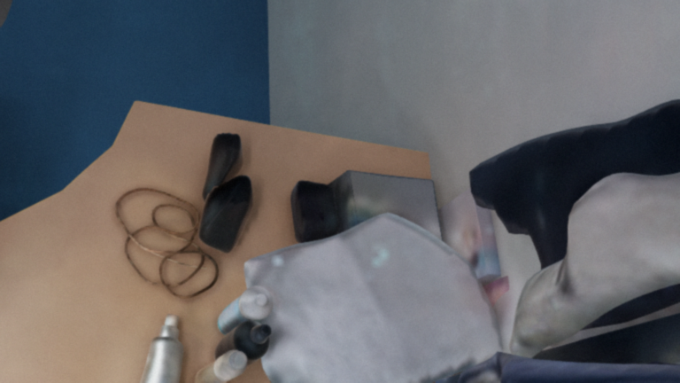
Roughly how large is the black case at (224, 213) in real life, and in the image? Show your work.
Actual span ≈ 10.4 cm
Endpoints: (210, 247), (242, 175)
Span in pixels = √((242 - 210)² + (247 - 175)²) = 79 px
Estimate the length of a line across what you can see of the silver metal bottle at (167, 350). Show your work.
Actual span ≈ 4.2 cm
Endpoints: (150, 346), (183, 355)
Span in pixels = √((183 - 150)² + (355 - 346)²) = 34 px
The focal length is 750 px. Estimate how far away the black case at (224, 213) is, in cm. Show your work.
Depth = focal length × actual span / span in pixels = 750 × 10.4 / 79 = 98.7 cm
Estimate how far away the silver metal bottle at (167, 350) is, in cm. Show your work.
Depth = focal length × actual span / span in pixels = 750 × 4.2 / 34 = 92.6 cm
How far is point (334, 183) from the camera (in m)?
1.11
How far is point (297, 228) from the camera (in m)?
1.06
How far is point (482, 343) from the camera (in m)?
1.01
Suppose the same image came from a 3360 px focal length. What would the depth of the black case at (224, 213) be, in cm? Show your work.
Depth = focal length × actual span / span in pixels = 3360 × 10.4 / 79 = 442.3 cm
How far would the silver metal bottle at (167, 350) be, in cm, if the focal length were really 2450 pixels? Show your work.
Depth = focal length × actual span / span in pixels = 2450 × 4.2 / 34 = 302.6 cm
